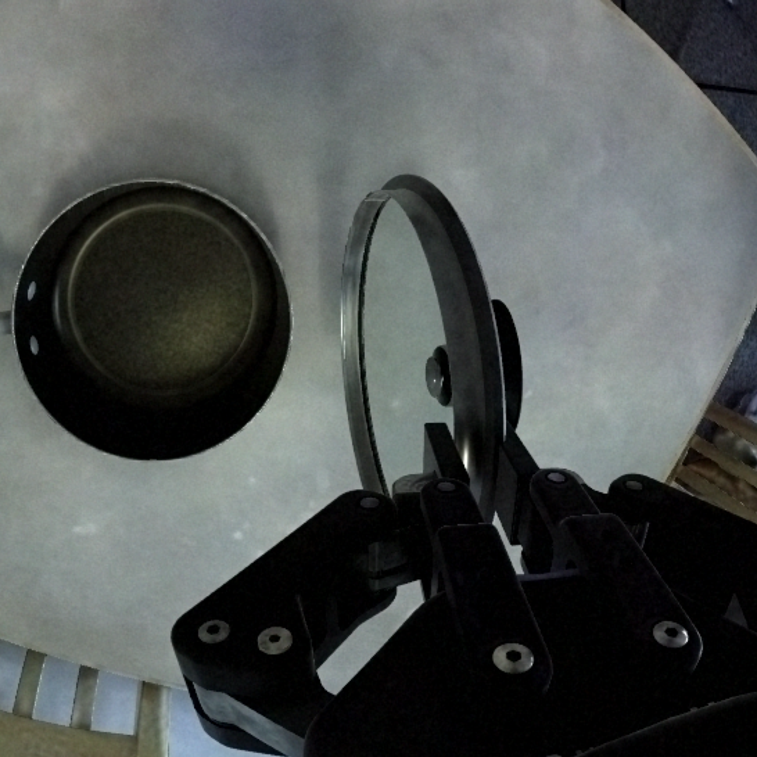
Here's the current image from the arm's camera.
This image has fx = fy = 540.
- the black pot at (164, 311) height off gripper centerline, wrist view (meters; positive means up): 0.008
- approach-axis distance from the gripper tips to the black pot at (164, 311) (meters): 0.198
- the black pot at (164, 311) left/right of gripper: left
